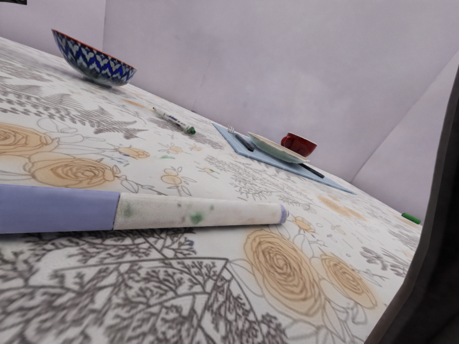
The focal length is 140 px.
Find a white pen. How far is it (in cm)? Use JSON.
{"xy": [225, 214], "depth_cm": 7.0}
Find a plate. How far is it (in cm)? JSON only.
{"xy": [266, 146], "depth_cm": 33.9}
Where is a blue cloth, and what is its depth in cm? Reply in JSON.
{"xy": [261, 156], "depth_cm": 29.5}
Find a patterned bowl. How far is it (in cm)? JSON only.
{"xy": [96, 67], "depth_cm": 24.6}
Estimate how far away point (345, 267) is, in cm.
8.5
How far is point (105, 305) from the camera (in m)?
0.034
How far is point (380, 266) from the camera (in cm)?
10.2
